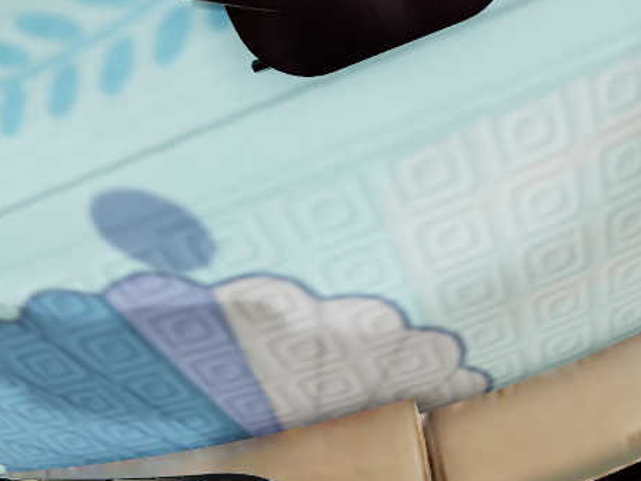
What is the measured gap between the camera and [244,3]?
0.099m

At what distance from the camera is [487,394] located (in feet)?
0.687

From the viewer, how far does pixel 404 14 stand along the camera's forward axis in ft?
0.330

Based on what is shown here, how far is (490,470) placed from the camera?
188 mm

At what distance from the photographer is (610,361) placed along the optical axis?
19.8 centimetres

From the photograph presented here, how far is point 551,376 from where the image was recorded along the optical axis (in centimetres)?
20.4

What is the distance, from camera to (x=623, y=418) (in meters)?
0.181

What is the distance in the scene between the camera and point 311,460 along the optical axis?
0.200 meters
